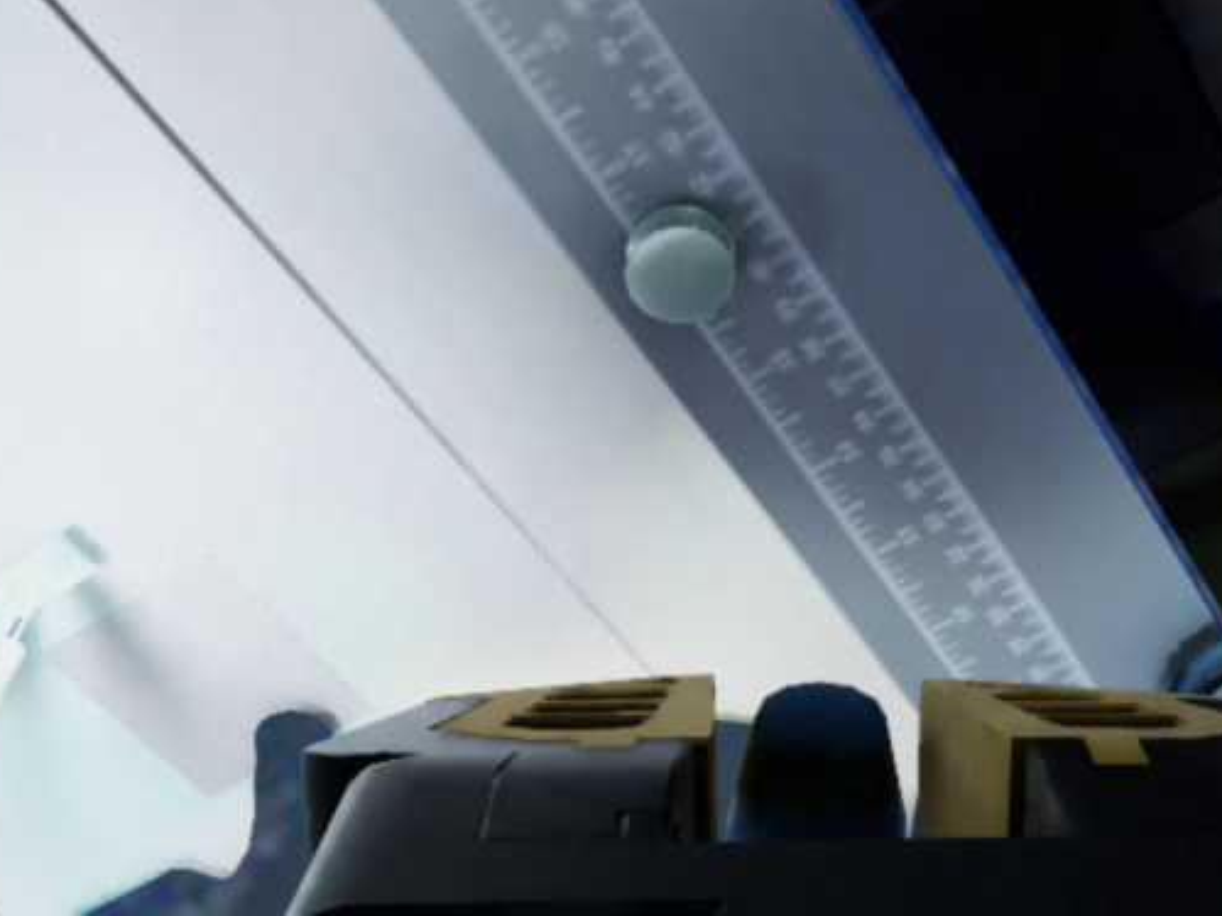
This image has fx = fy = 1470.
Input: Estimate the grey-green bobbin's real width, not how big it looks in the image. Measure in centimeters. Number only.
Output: 1.9
